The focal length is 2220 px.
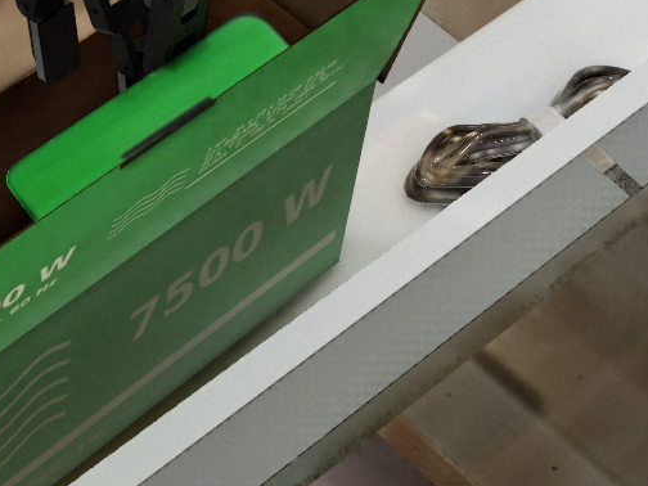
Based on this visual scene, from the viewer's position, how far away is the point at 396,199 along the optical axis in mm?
1310

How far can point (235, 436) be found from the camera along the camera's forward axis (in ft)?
3.62

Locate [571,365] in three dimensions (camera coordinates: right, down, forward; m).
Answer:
(0.223, 0.111, 2.000)

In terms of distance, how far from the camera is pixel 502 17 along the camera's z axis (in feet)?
4.64

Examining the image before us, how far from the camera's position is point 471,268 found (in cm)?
120.3

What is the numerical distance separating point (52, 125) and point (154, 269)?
0.416ft

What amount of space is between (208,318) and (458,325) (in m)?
0.15

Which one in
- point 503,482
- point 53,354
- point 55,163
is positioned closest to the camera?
point 55,163

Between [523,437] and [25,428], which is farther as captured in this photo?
[523,437]

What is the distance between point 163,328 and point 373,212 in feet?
0.67

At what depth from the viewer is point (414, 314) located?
118.3 centimetres

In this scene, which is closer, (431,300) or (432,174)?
(431,300)

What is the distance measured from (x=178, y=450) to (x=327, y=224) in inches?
8.21

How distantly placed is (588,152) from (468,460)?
672 mm

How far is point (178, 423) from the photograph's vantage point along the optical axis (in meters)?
1.07

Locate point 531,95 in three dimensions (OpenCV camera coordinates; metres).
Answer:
(0.129, -0.091, 1.376)

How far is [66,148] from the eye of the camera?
0.94 meters

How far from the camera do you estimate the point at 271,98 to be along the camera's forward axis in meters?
1.03

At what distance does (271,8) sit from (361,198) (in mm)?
166

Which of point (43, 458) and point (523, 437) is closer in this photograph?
point (43, 458)

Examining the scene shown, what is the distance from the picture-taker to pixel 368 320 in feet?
3.73

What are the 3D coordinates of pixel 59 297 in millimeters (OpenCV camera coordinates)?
(-121, 25, 1021)

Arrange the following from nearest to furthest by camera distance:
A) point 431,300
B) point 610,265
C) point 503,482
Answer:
1. point 431,300
2. point 503,482
3. point 610,265
